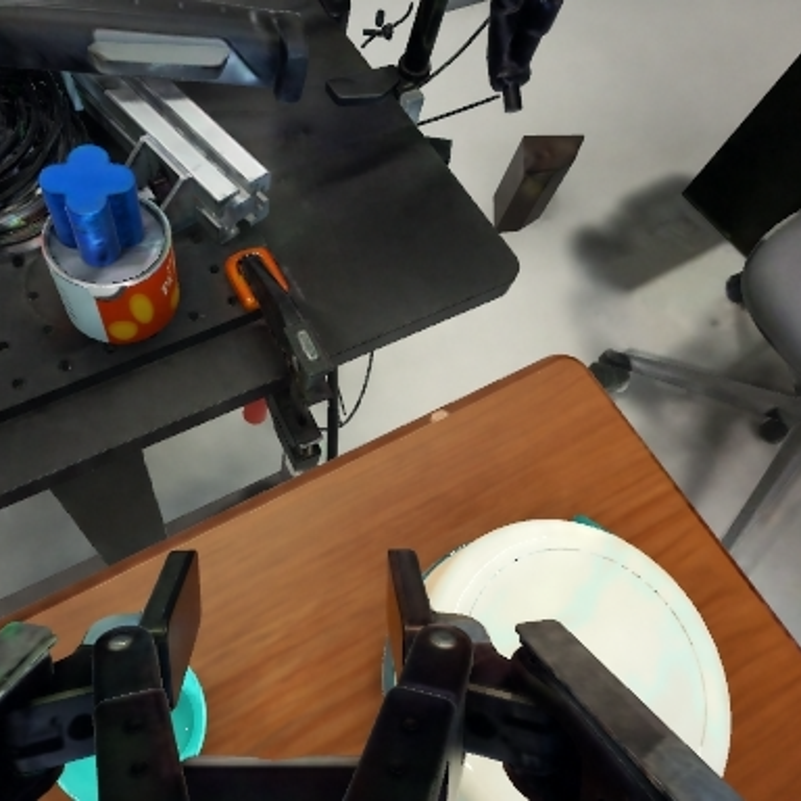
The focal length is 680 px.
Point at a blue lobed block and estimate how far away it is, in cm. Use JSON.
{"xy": [92, 203], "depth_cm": 31.4}
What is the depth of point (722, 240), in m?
1.502
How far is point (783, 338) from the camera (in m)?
0.783
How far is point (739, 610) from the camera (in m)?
0.326
